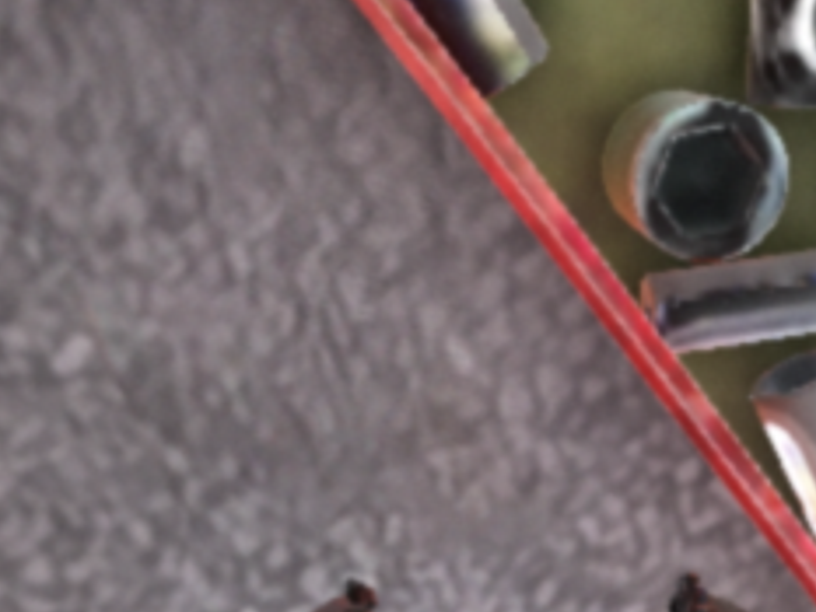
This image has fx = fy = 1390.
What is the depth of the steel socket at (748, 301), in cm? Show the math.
True span ≈ 1.4 cm
Opposite edges: (742, 260), (754, 338)
Apparent span = √((754 − 742)² + (338 − 260)²) = 79 px
Depth = focal length × true span / apparent span = 1390 × 1.4 / 79 = 24.6 cm
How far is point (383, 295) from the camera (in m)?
0.254
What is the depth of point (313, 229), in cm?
24.9
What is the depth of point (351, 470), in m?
0.265
